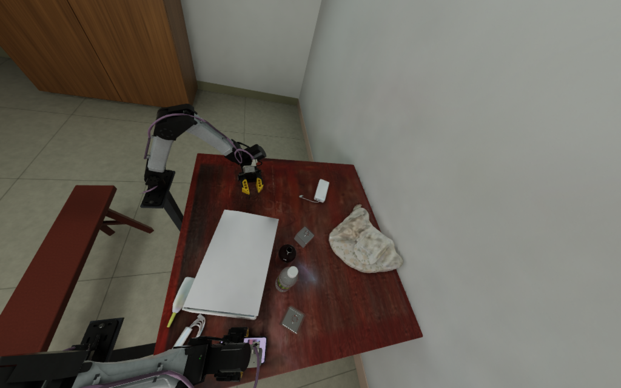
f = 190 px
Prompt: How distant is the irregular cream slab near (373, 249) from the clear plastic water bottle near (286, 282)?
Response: 51.0 cm

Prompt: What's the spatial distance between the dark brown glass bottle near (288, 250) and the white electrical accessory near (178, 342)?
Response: 45.8 cm

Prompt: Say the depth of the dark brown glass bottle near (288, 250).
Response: 83.9 cm

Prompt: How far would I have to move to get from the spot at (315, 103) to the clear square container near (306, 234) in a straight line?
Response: 187.1 cm

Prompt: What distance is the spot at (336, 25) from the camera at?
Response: 170.0 cm

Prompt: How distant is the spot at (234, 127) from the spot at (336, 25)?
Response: 153.0 cm

